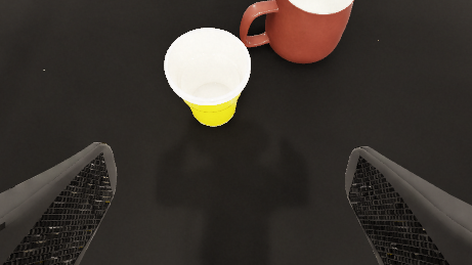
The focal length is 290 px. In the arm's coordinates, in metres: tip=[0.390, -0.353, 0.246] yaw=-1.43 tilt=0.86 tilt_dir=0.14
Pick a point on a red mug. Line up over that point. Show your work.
Red mug: pixel (325, 1)
Spot straight below the gripper: (233, 206)
Gap right in the picture ≈ 0.107 m
Gap up in the picture ≈ 0.242 m
Picture right, in the arm's axes = (cos(yaw), sin(yaw)) = (cos(-1.43), sin(-1.43)) = (0.140, -0.990)
Picture up, in the arm's axes = (-sin(yaw), cos(yaw)) = (0.990, 0.140)
Move = gap right × picture right + gap up × picture up = 0.107 × (0.140, -0.990) + 0.242 × (0.990, 0.140) = (0.255, -0.072) m
Target = tip + move = (0.390, -0.353) + (0.255, -0.072) = (0.645, -0.425) m
Distance to move = √(0.255² + (-0.072)²) = 0.265 m
Lined up before the move (within 0.02 m)? 0.265 ≥ 0.02, so no
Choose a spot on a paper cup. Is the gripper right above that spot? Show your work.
Paper cup: pixel (204, 74)
Spot straight below the gripper: (233, 206)
Gap right in the picture ≈ -0.035 m
Gap up in the picture ≈ 0.137 m
Picture right, in the arm's axes = (cos(yaw), sin(yaw)) = (cos(-1.43), sin(-1.43)) = (0.140, -0.990)
Picture up, in the arm's axes = (-sin(yaw), cos(yaw)) = (0.990, 0.140)
Move = gap right × picture right + gap up × picture up = -0.035 × (0.140, -0.990) + 0.137 × (0.990, 0.140) = (0.131, 0.054) m
Target = tip + move = (0.390, -0.353) + (0.131, 0.054) = (0.521, -0.299) m
Distance to move = √(0.131² + 0.054²) = 0.142 m
Lined up (within 0.02 m)? 0.142 ≥ 0.02, so no
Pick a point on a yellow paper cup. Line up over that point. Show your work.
Yellow paper cup: pixel (226, 105)
Spot straight below the gripper: (233, 206)
Gap right in the picture ≈ -0.008 m
Gap up in the picture ≈ 0.085 m
Picture right, in the arm's axes = (cos(yaw), sin(yaw)) = (cos(-1.43), sin(-1.43)) = (0.140, -0.990)
Picture up, in the arm's axes = (-sin(yaw), cos(yaw)) = (0.990, 0.140)
Move = gap right × picture right + gap up × picture up = -0.008 × (0.140, -0.990) + 0.085 × (0.990, 0.140) = (0.083, 0.020) m
Target = tip + move = (0.390, -0.353) + (0.083, 0.020) = (0.473, -0.333) m
Distance to move = √(0.083² + 0.020²) = 0.085 m
Lined up before the move (within 0.02 m)? 0.085 ≥ 0.02, so no
